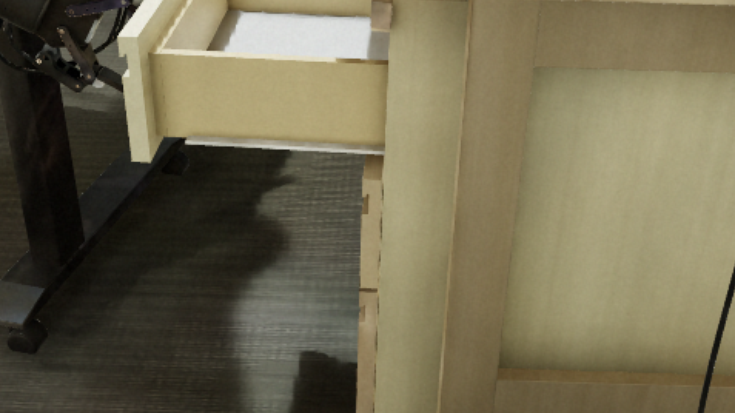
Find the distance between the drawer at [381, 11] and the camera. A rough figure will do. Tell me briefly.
The drawer at [381, 11] sits about 34 in away.

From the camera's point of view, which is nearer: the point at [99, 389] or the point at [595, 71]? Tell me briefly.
The point at [595, 71] is closer to the camera.

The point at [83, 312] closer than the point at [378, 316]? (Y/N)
N

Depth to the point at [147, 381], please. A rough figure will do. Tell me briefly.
Its depth is about 58 in.

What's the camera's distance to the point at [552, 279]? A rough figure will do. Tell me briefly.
About 40 in from the camera.

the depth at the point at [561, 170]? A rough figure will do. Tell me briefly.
37 in or so.

